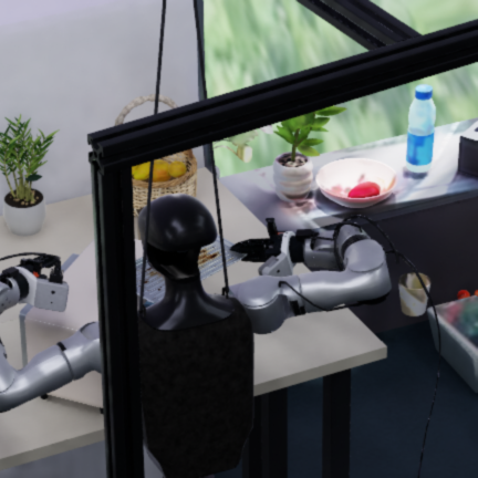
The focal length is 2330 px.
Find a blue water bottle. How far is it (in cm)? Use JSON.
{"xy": [415, 160], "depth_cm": 557.5}
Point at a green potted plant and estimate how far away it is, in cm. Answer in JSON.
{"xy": [31, 209], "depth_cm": 457.5}
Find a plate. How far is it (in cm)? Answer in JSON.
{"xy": [331, 175], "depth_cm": 554.8}
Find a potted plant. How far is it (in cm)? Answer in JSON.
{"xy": [294, 179], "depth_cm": 546.2}
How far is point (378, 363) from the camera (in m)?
5.52
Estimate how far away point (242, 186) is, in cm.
558.3
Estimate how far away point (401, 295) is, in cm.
545.1
